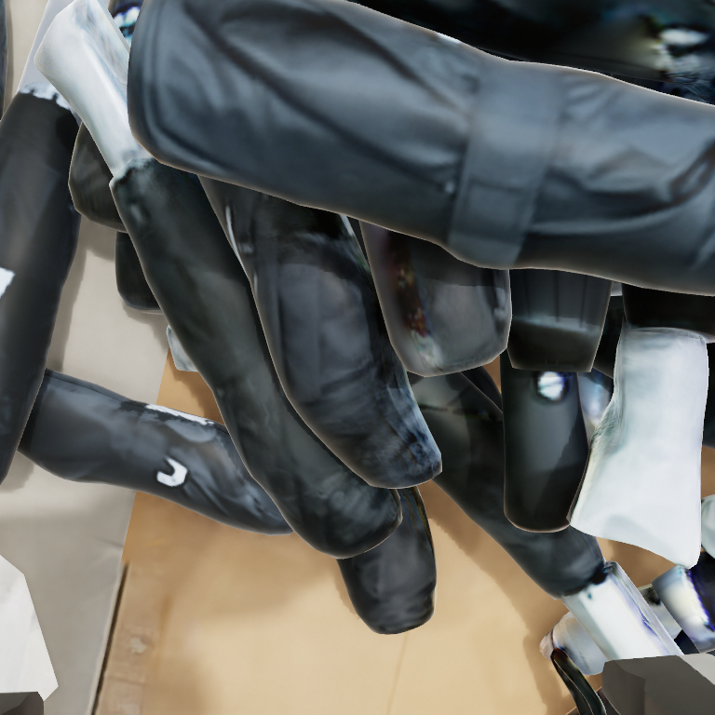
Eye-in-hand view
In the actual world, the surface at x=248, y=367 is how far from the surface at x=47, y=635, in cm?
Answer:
25.9 cm
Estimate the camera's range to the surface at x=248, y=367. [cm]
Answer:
26.9 cm
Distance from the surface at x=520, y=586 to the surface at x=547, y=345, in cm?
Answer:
24.3 cm
